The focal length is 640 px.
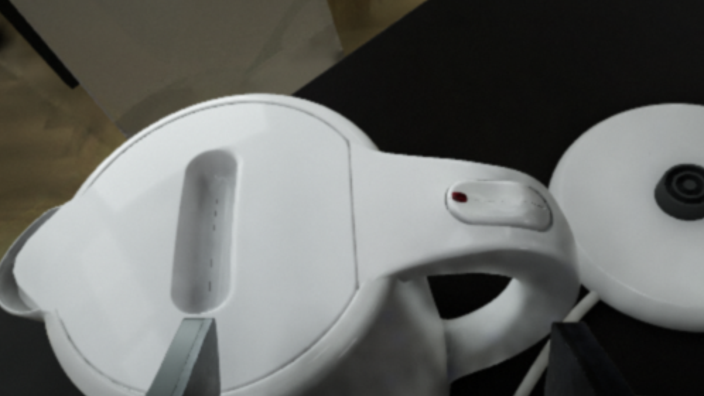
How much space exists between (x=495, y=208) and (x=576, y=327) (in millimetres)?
65

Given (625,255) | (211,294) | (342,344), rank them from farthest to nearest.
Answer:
(625,255), (211,294), (342,344)

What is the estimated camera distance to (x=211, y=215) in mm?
221

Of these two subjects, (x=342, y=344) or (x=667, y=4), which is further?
(x=667, y=4)

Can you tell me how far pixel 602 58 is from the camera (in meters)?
0.415

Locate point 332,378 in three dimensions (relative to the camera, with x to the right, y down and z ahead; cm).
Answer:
(-0.5, 5.1, 18.3)

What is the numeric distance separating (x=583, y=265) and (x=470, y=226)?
0.158 m

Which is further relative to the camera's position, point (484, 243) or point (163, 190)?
point (163, 190)

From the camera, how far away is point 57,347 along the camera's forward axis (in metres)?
0.198

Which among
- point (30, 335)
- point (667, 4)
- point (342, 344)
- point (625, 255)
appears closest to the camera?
point (342, 344)

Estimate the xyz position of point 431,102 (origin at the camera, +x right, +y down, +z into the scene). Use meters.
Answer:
(0.053, -0.063, 0.427)

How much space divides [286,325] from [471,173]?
7.6 centimetres

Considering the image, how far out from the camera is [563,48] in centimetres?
42.6

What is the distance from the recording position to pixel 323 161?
214 mm

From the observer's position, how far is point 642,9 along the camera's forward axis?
430mm

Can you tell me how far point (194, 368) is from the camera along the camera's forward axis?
12.6 cm

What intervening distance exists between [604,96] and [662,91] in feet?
0.109

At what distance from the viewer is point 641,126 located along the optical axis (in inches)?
14.23

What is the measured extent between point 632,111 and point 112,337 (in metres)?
0.305

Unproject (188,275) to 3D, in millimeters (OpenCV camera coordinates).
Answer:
(-52, 25, 206)

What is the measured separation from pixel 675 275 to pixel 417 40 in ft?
0.778

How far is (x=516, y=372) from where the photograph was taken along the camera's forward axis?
1.055ft

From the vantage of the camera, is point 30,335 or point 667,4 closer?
point 30,335
